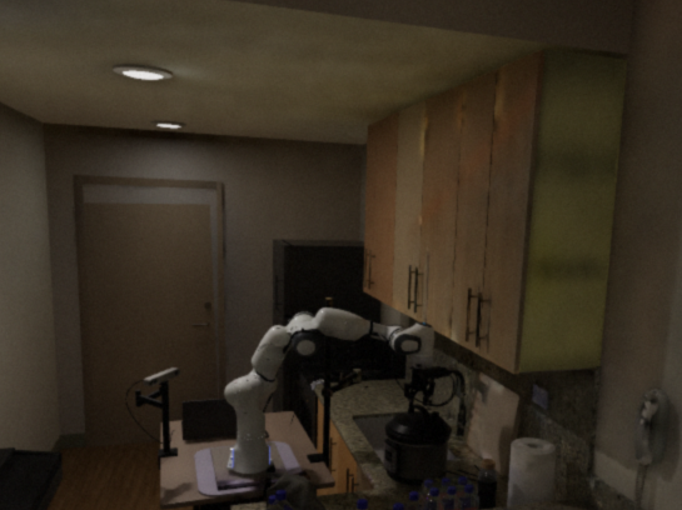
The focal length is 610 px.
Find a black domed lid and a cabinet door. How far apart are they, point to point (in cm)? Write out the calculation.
Black domed lid: pixel (402, 433), depth ≈ 245.5 cm
Cabinet door: pixel (441, 248), depth ≈ 259.7 cm
Difference in the image plane ≈ 77.0 cm
Depth difference = 259.7 − 245.5 = 14.2 cm
Straight-line distance = √(difference in the image plane² + depth difference²) = √(77.0² + 14.2²) = 78.3 cm
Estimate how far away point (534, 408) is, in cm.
248.4
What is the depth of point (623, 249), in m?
1.977
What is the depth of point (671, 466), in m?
1.789
